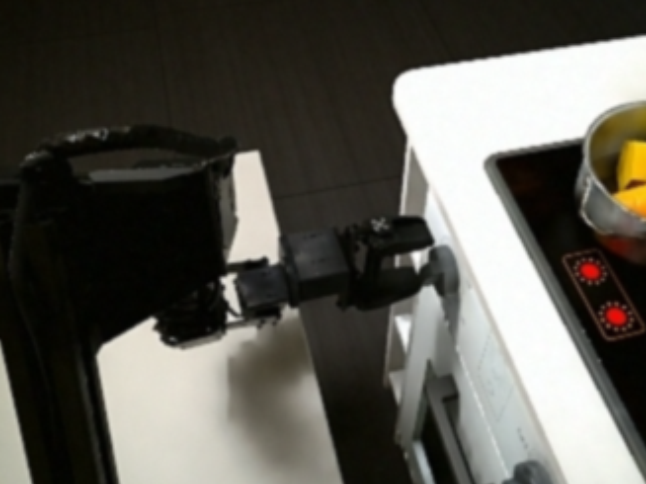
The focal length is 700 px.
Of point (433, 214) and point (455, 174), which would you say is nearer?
point (455, 174)

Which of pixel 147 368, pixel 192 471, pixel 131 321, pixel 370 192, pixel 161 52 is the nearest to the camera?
pixel 131 321

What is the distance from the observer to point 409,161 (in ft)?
2.104

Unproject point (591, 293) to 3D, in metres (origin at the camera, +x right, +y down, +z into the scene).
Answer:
(0.175, 0.034, 0.441)

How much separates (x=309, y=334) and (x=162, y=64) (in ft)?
2.373

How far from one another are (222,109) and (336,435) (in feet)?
2.331

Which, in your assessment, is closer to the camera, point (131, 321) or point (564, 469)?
point (131, 321)

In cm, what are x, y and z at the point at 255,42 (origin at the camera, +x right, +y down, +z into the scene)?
(-14.3, -43.0, 152.5)

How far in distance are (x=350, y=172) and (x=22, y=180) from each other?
3.576 ft

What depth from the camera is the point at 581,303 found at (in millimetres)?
436

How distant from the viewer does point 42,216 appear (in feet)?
0.709

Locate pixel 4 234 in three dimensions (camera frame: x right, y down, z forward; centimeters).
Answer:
(-9.1, -0.2, 20.9)

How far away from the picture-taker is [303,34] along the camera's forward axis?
154.1 cm

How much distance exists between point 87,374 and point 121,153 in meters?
1.146

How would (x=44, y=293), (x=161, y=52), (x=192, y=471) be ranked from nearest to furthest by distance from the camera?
(x=44, y=293) < (x=192, y=471) < (x=161, y=52)

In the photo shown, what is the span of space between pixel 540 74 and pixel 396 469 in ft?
1.906

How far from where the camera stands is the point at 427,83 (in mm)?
578

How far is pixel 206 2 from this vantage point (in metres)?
1.617

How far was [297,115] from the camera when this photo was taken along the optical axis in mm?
1379

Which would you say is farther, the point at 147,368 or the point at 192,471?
the point at 147,368

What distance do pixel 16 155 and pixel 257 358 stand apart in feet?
3.112

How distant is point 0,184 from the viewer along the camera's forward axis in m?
0.222

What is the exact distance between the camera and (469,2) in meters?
1.612
